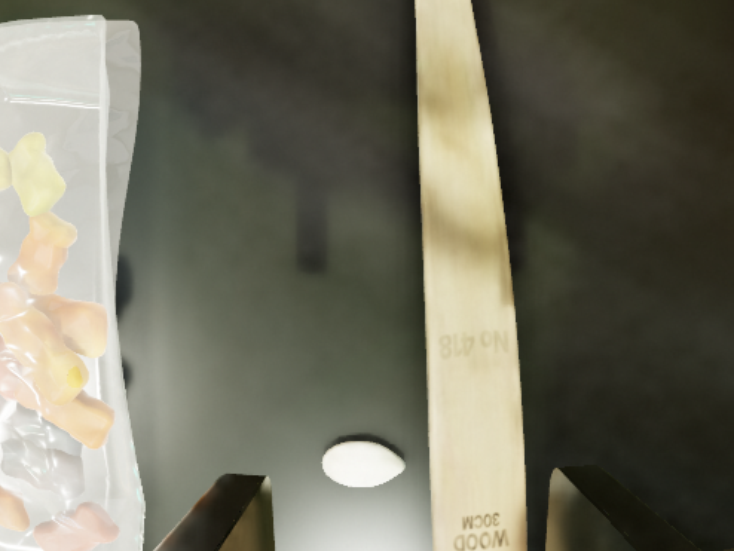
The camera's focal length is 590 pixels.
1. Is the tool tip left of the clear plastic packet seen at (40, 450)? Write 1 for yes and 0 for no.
0
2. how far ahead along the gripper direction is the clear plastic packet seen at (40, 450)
approx. 3.5 centimetres
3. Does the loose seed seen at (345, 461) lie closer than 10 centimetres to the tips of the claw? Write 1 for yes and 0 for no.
1
